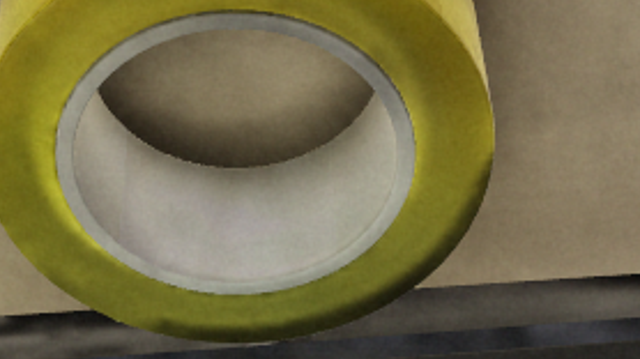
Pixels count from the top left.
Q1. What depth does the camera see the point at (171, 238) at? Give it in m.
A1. Looking through the camera, the point at (171, 238) is about 0.171 metres away.

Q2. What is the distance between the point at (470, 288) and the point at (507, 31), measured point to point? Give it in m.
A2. The distance from the point at (470, 288) to the point at (507, 31) is 0.045 metres.

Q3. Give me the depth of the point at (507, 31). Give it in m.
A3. Relative to the camera, the point at (507, 31) sits at a depth of 0.173 metres.

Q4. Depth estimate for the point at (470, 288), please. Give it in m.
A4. The point at (470, 288) is at a depth of 0.209 metres.

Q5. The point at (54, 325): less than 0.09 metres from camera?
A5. No.

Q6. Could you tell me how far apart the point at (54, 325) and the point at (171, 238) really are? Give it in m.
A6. The Euclidean distance from the point at (54, 325) to the point at (171, 238) measures 0.045 metres.

